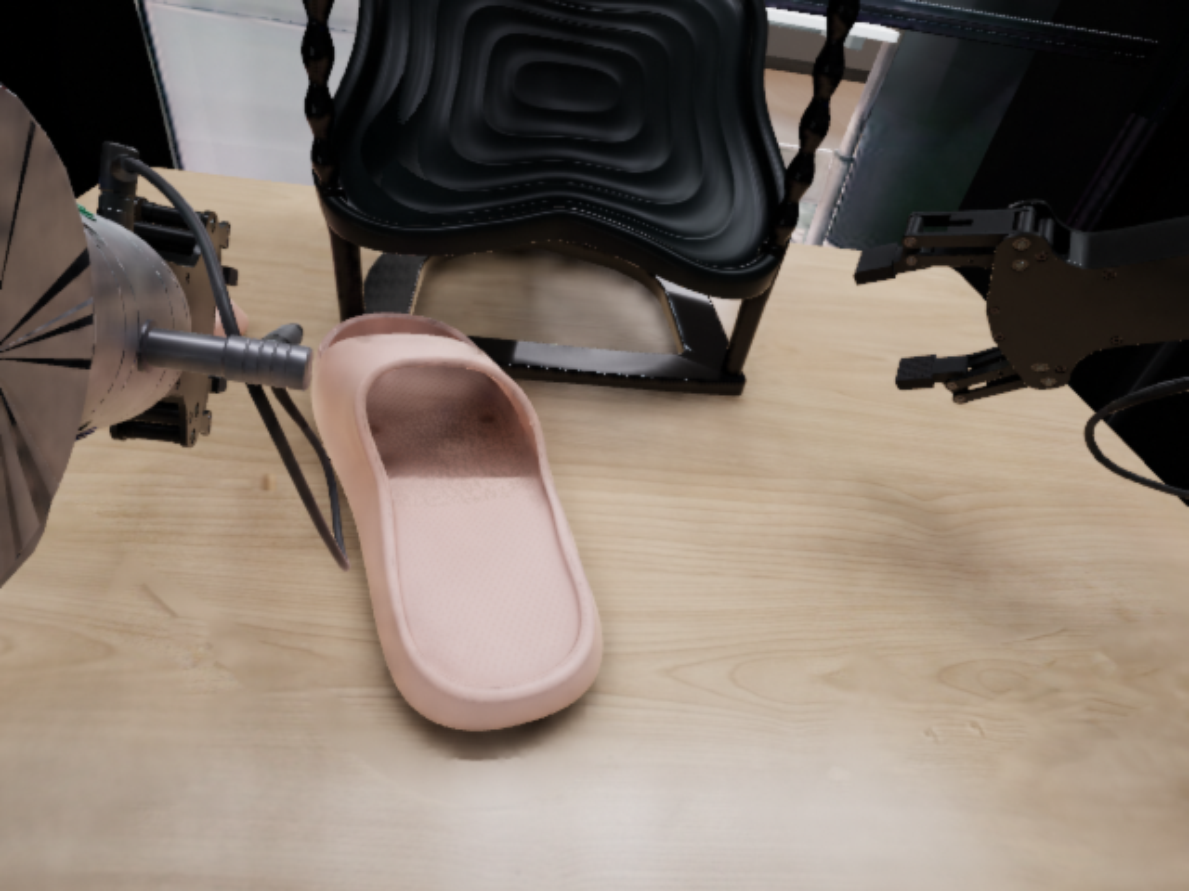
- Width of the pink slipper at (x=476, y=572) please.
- about 9.1 centimeters
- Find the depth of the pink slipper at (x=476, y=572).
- about 28.5 centimeters
